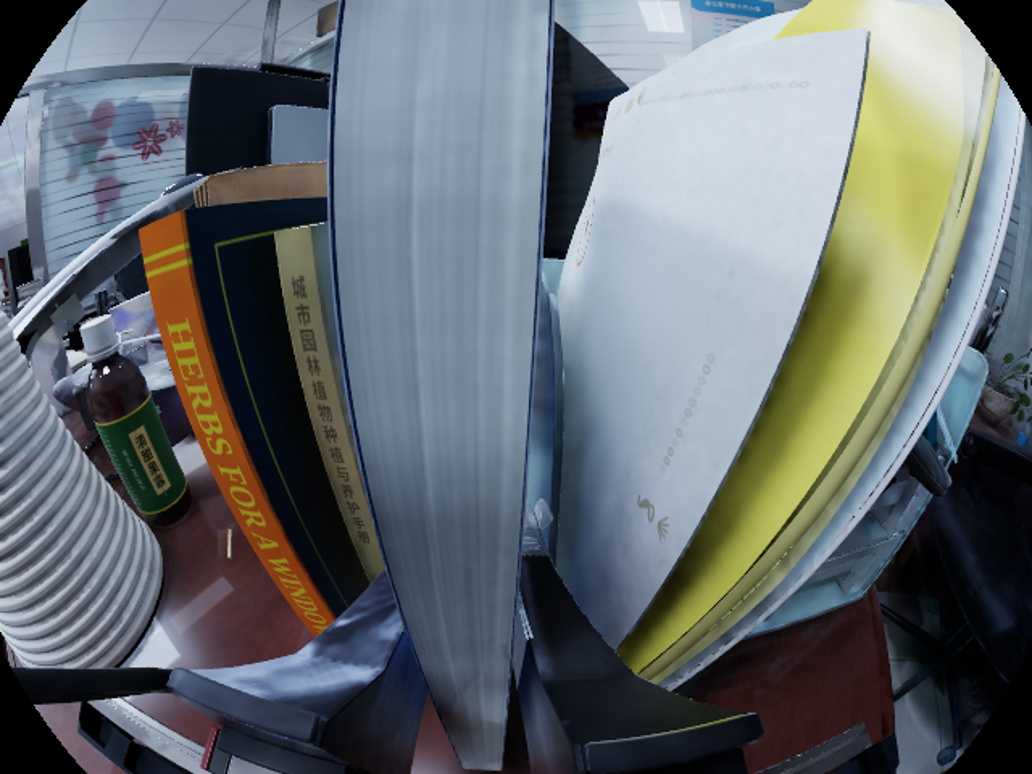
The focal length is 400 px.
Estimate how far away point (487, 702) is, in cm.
6.8
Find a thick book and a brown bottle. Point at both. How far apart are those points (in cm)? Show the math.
Thick book: pixel (461, 424), depth: about 3.6 cm
Brown bottle: pixel (115, 382), depth: about 17.7 cm
Gap across the image: about 27.4 cm
Depth gap = 17.7 - 3.6 = 14.1 cm
Distance = sqrt(gap across the image^2 + depth gap^2) = sqrt(27.4^2 + 14.1^2) = 30.8 cm
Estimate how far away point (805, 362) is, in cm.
7.3
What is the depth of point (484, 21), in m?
0.02
